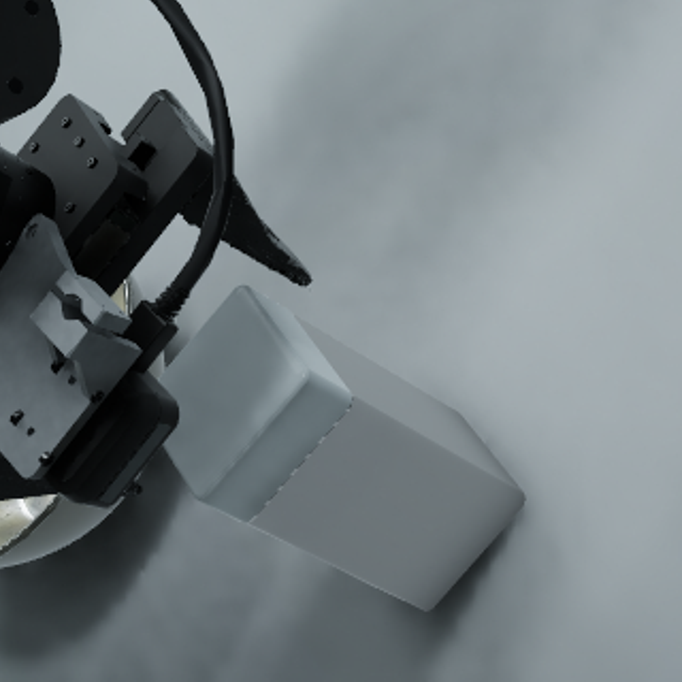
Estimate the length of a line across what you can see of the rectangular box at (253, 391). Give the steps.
True size: about 6.5 cm
Endpoints: (181, 476), (305, 332)
Size in the image = sqrt((305 - 181)^2 + (476 - 332)^2) = 190 px
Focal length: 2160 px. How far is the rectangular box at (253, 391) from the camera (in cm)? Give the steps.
Depth = focal length * true size / size in the image = 2160 * 6.5 / 190 = 73.9 cm
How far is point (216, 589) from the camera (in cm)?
88.4
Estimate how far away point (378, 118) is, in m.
0.950
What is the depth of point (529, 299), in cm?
84.3
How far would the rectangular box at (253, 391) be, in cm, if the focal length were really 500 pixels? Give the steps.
Depth = focal length * true size / size in the image = 500 * 6.5 / 190 = 17.1 cm
